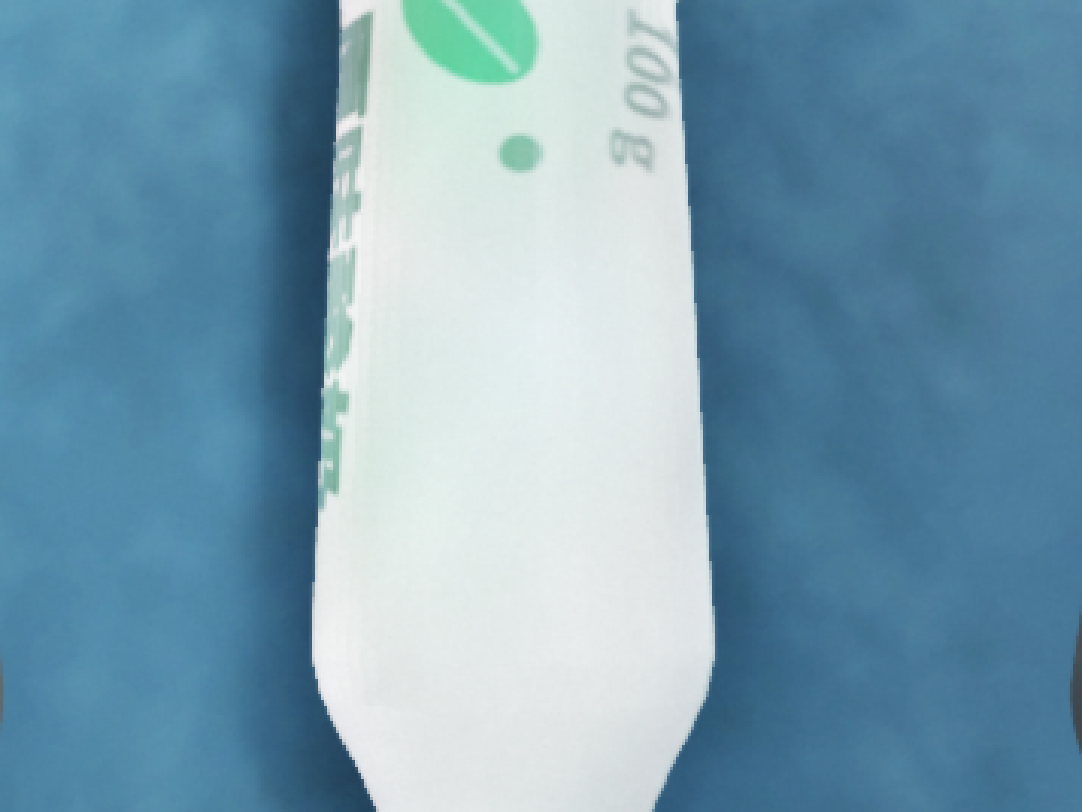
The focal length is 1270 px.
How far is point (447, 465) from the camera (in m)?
0.113
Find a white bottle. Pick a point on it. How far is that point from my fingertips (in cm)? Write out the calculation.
Where the fingertips would meet: pixel (538, 588), depth ≈ 8.2 cm
White bottle: pixel (468, 559), depth ≈ 11.1 cm
Ahead = object depth - fingertip depth = 11.1 - 8.2 = 2.9 cm
Right of the fingertips ≈ -0.5 cm
Down from the fingertips ≈ 0.5 cm
Straight-line distance = √(ahead² + right² + down²) = √(2.9² + (-0.5)² + 0.5²) = 3.0 cm
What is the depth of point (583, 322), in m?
0.117
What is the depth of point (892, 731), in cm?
14.5
